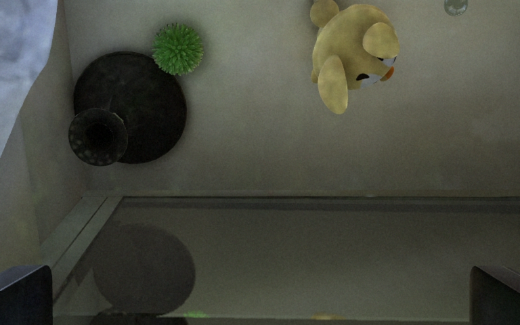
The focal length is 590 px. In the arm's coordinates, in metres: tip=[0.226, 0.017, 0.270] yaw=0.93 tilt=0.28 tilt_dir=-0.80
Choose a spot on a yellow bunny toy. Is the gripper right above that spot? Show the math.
Yellow bunny toy: pixel (345, 36)
Spot straight below the gripper: (280, 58)
Error right in the picture ≈ 0.043 m
Error up in the picture ≈ 0.028 m
Picture right, in the arm's axes = (cos(yaw), sin(yaw)) = (cos(0.93), sin(0.93)) = (0.598, 0.802)
Picture up, in the arm's axes = (-sin(yaw), cos(yaw)) = (-0.802, 0.598)
Move = error right · picture right + error up · picture up = 0.043 · (0.598, 0.802) + 0.028 · (-0.802, 0.598) = (0.003, 0.051) m
Goal = tip + move = (0.226, 0.017) + (0.003, 0.051) = (0.229, 0.068) m
Length of the move = √(0.003² + 0.051²) = 0.051 m
Lined up (within 0.02 m)? 0.051 ≥ 0.02, so no
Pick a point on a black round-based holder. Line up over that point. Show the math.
Black round-based holder: pixel (114, 95)
Spot straight below the gripper: (280, 58)
Error right in the picture ≈ -0.130 m
Error up in the picture ≈ -0.027 m
Picture right, in the arm's axes = (cos(yaw), sin(yaw)) = (cos(0.93), sin(0.93)) = (0.598, 0.802)
Picture up, in the arm's axes = (-sin(yaw), cos(yaw)) = (-0.802, 0.598)
Move = error right · picture right + error up · picture up = -0.130 · (0.598, 0.802) + (-0.027) · (-0.802, 0.598) = (-0.056, -0.120) m
Goal = tip + move = (0.226, 0.017) + (-0.056, -0.120) = (0.170, -0.103) m
Length of the move = √((-0.056)² + (-0.120)²) = 0.132 m
Lined up to begin with (within 0.02 m)? 0.132 ≥ 0.02, so no
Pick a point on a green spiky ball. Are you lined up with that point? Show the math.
Green spiky ball: pixel (173, 46)
Spot straight below the gripper: (280, 58)
Error right in the picture ≈ -0.079 m
Error up in the picture ≈ 0.014 m
Picture right, in the arm's axes = (cos(yaw), sin(yaw)) = (cos(0.93), sin(0.93)) = (0.598, 0.802)
Picture up, in the arm's axes = (-sin(yaw), cos(yaw)) = (-0.802, 0.598)
Move = error right · picture right + error up · picture up = -0.079 · (0.598, 0.802) + 0.014 · (-0.802, 0.598) = (-0.058, -0.055) m
Goal = tip + move = (0.226, 0.017) + (-0.058, -0.055) = (0.168, -0.038) m
Length of the move = √((-0.058)² + (-0.055)²) = 0.080 m
Lined up (within 0.02 m)? 0.080 ≥ 0.02, so no
